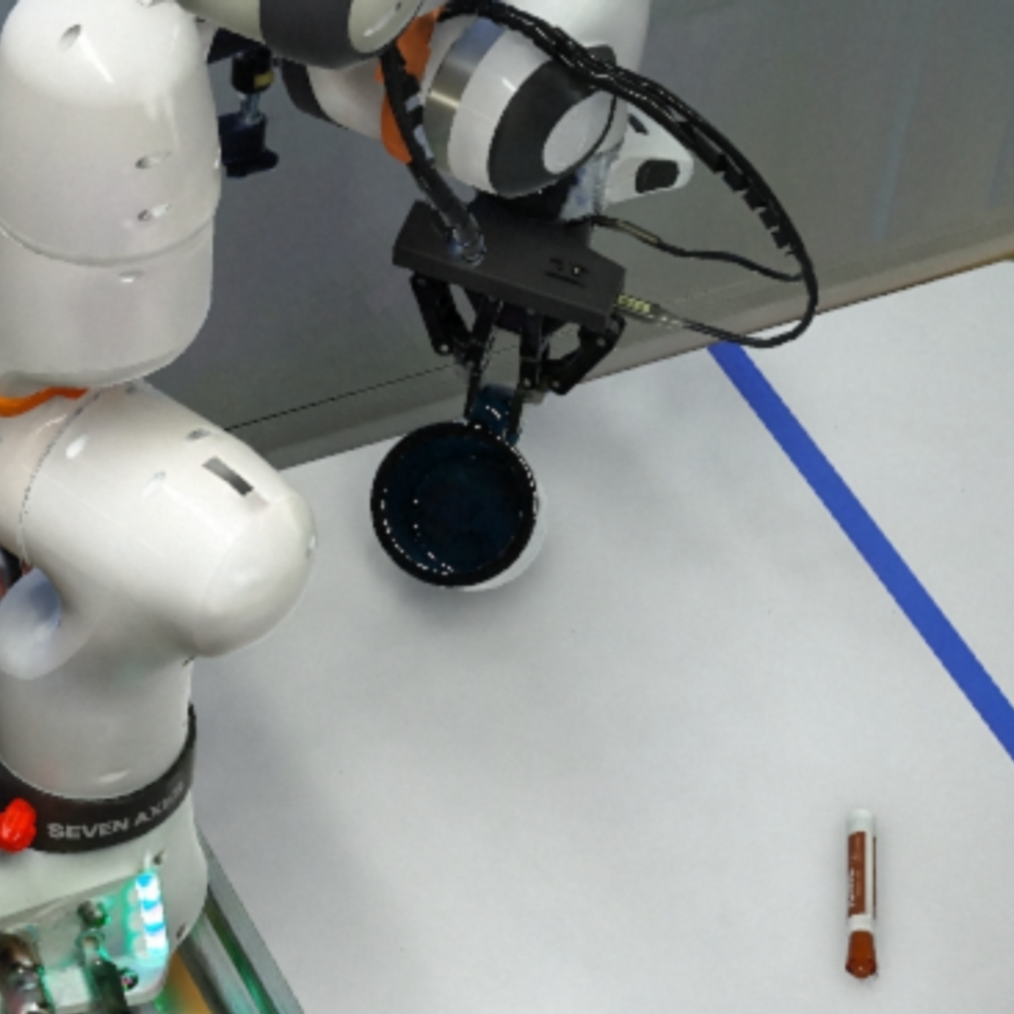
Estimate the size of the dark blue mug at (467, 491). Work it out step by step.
Physical size ≈ 10.7 cm
Edges: (370, 518), (535, 473)
Size in pixels = sqrt((535 - 370)^2 + (518 - 473)^2) = 171 px
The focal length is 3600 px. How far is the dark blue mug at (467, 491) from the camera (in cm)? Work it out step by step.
Distance from the camera = focal length * physical size / size in pixels = 3600 * 10.7 / 171 = 225.3 cm
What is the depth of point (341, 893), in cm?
215.0
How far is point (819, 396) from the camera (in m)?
2.478
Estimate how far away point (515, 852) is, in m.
2.182
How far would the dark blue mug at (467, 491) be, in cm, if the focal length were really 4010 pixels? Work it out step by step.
Distance from the camera = focal length * physical size / size in pixels = 4010 * 10.7 / 171 = 250.9 cm
